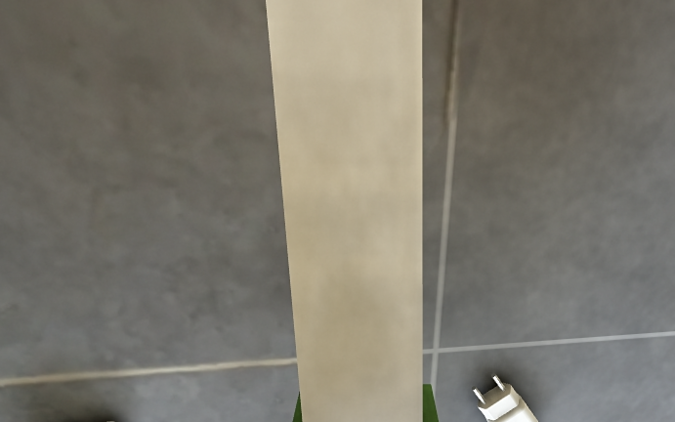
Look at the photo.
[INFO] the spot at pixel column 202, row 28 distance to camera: 21.5 cm.
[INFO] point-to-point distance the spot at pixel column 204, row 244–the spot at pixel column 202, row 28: 12.4 cm.
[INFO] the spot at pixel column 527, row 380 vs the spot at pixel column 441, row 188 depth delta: 4.3 cm.
